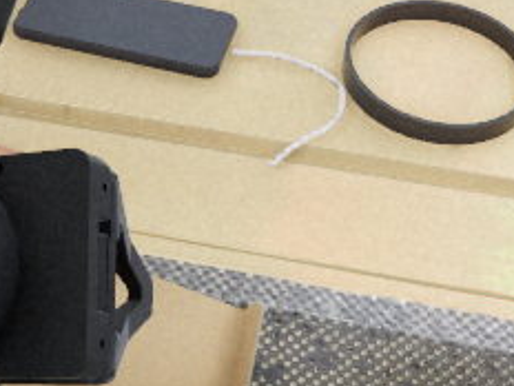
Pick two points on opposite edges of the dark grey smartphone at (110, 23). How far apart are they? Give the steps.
Actual size ≈ 15.8 cm
Edge pixels: (22, 5), (230, 48)
Apparent size = √((230 - 22)² + (48 - 5)²) = 212 px
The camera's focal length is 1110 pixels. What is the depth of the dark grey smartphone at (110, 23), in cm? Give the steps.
Distance = focal length · actual size / apparent size = 1110 · 15.8 / 212 = 82.7 cm
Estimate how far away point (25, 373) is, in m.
0.315
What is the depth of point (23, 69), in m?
0.789
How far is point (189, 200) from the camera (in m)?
0.711
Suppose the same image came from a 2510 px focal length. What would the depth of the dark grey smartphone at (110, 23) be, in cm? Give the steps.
Distance = focal length · actual size / apparent size = 2510 · 15.8 / 212 = 187.1 cm
